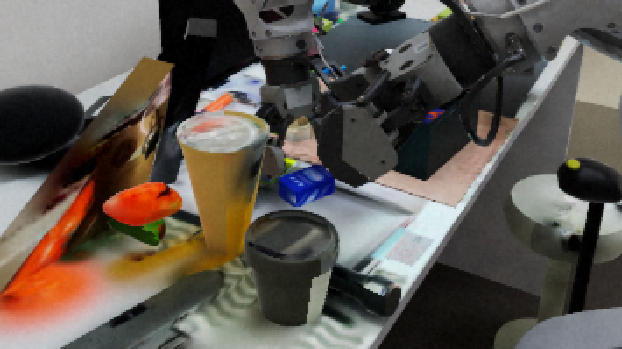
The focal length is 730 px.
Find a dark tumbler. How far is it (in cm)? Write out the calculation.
Pixel: (296, 283)
Endpoints: (291, 210), (291, 326)
Size in the image = 326 - 210 = 116 px
Real size: about 11.3 cm
Depth = focal length * real size / size in the image = 730 * 11.3 / 116 = 71.1 cm
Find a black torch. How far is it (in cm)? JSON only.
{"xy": [349, 281], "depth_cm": 74.5}
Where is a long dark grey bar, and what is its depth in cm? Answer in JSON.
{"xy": [193, 292], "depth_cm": 76.0}
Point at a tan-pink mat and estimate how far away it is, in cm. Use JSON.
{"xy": [470, 163], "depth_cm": 102.2}
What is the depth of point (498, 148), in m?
1.066
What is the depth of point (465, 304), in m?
1.865
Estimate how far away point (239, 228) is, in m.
0.813
